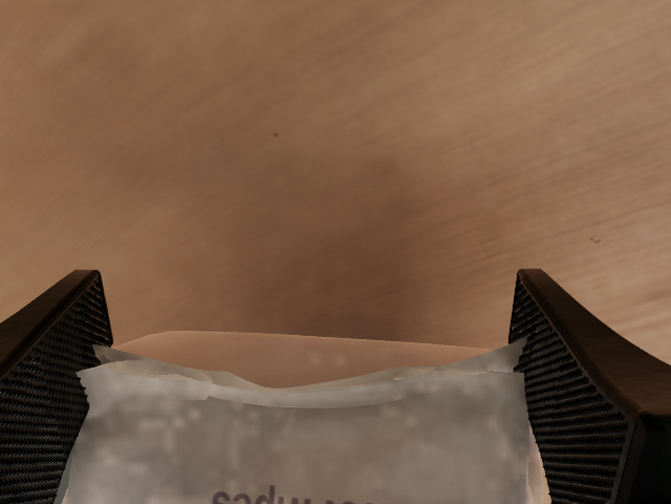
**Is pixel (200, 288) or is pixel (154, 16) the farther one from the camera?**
pixel (200, 288)

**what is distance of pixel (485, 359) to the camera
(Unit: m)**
0.162

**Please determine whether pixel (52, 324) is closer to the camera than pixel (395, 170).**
Yes

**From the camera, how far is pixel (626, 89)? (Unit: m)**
0.173

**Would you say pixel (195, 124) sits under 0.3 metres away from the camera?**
Yes

